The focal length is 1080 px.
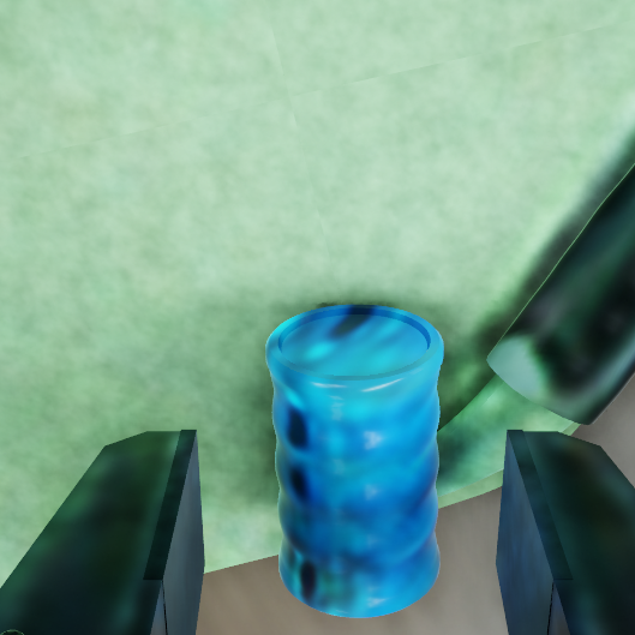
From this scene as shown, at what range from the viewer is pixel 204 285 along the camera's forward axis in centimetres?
14.5

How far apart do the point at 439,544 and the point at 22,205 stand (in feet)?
0.264

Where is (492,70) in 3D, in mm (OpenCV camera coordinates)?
(21, -30, 131)

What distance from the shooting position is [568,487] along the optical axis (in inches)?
4.86

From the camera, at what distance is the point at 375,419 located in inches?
5.06

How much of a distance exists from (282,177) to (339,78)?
1.5 cm

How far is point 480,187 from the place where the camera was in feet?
0.454

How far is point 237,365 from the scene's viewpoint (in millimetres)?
151

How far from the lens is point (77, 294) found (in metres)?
0.146

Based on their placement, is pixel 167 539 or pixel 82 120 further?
pixel 82 120

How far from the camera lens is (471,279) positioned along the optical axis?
14.4 centimetres

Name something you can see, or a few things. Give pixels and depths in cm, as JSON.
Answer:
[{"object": "blue cylinder", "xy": [361, 550], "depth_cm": 13.6}]

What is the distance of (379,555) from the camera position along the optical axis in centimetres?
13.7

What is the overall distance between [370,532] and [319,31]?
6.2 cm

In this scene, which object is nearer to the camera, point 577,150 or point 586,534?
point 586,534

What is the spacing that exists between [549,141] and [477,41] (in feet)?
0.052

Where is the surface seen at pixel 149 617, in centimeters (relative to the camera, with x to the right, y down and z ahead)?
(-1.6, 2.9, 10.3)
